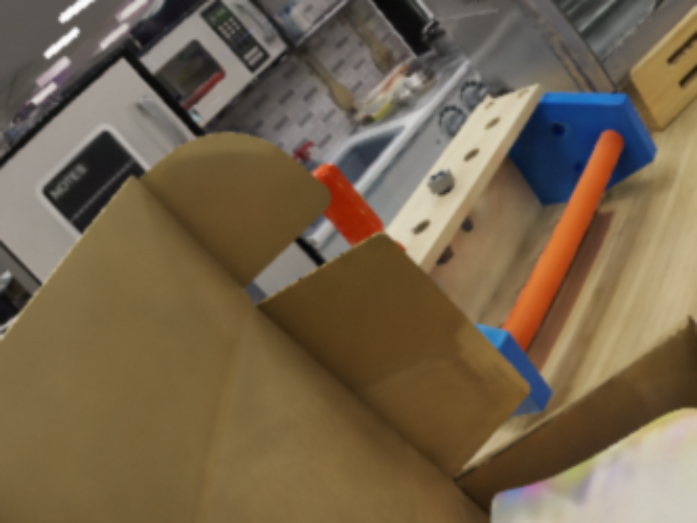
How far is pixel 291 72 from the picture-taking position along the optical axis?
4.025 ft

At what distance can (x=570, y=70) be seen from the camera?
533mm

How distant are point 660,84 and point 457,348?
0.398 metres

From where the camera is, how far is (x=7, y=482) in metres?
0.118

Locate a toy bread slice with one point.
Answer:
(666, 501)

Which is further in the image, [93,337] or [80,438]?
[93,337]

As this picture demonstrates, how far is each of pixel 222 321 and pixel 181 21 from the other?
897 mm

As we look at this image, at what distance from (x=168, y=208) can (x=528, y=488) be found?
209 millimetres

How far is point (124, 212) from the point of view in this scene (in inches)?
9.01

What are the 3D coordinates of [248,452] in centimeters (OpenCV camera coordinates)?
(-3.1, 6.1, 20.2)

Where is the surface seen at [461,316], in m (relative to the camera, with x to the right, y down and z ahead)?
(0.048, 0.024, 0.280)

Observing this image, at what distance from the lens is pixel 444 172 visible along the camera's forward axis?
465 millimetres

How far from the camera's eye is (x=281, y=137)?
1.215 meters

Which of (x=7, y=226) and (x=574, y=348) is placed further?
(x=7, y=226)

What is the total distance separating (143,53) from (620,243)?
791 millimetres

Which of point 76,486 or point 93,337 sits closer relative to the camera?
point 76,486

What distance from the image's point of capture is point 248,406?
220 mm

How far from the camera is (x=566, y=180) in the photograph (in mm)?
547
